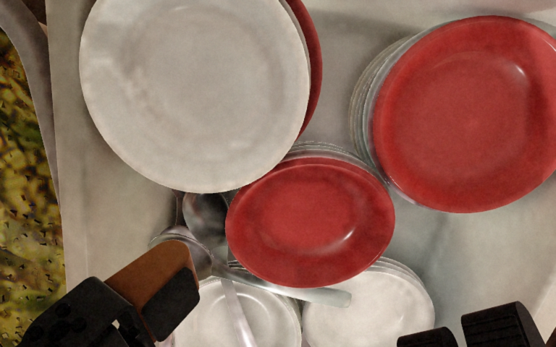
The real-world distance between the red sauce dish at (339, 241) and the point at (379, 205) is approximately 0.040 m.
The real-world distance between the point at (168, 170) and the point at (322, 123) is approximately 0.112 m.
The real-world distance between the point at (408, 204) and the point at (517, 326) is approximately 0.123 m.
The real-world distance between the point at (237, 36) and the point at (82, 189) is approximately 0.100 m.
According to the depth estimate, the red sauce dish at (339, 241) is 0.209 m from the camera.
